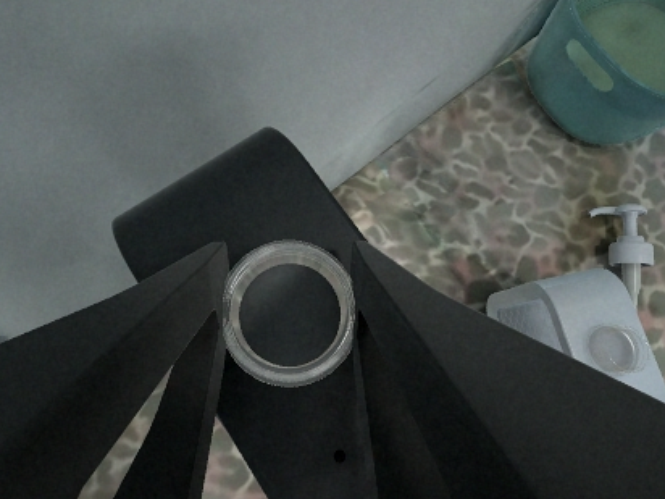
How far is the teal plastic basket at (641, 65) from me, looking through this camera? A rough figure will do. 46 cm
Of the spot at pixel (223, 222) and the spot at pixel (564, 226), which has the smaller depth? the spot at pixel (223, 222)
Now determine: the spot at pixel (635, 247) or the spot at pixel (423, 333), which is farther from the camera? the spot at pixel (635, 247)
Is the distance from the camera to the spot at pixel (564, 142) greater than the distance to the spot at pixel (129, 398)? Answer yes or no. yes
